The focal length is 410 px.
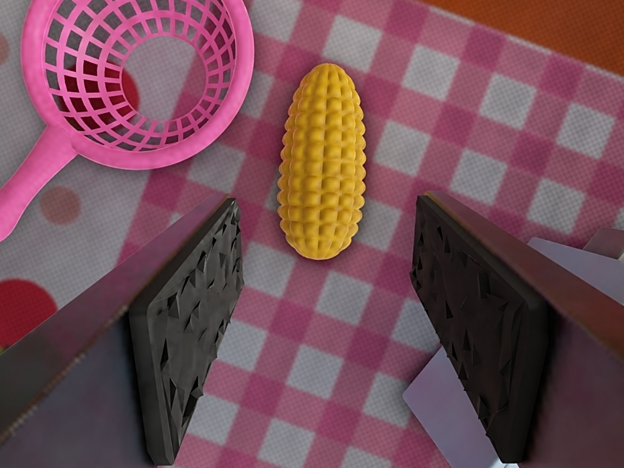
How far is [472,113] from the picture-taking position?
14.5 centimetres

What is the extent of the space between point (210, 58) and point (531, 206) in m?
0.126

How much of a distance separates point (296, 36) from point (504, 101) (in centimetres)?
7.8

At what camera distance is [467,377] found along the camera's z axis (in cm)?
6.2

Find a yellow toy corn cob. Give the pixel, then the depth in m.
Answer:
(319, 216), 0.123 m

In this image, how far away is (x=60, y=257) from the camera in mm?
147

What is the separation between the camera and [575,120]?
14.5cm

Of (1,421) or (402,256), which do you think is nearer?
(1,421)

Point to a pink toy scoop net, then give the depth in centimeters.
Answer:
(7,208), 12.3 centimeters

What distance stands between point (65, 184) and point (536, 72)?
17.4 centimetres

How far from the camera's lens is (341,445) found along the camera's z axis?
0.149 meters

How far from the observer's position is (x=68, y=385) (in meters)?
0.033

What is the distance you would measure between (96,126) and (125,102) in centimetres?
1.3

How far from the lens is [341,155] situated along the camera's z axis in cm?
12.2

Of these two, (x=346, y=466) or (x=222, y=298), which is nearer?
(x=222, y=298)

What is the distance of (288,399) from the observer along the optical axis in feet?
0.487

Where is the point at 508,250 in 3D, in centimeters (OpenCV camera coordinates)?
(2.7, 0.2, 5.6)

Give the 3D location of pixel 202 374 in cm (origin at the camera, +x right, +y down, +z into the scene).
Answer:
(-1.7, 2.2, 6.3)

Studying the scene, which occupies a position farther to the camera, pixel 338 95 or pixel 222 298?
pixel 338 95
